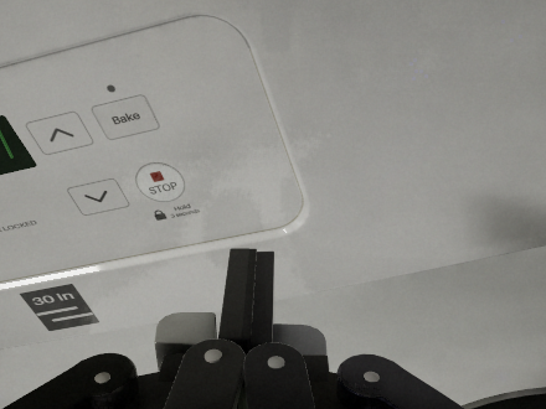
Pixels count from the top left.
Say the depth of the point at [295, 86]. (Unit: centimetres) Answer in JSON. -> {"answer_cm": 21.8}
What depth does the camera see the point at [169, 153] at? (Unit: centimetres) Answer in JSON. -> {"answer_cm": 24.0}
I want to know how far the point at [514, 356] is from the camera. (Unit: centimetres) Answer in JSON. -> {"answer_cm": 36.5}
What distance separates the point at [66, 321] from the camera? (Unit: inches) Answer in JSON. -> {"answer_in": 11.8}
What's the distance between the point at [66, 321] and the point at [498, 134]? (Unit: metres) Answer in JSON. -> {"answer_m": 0.193}
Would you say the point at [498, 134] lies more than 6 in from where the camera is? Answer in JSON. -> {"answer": true}
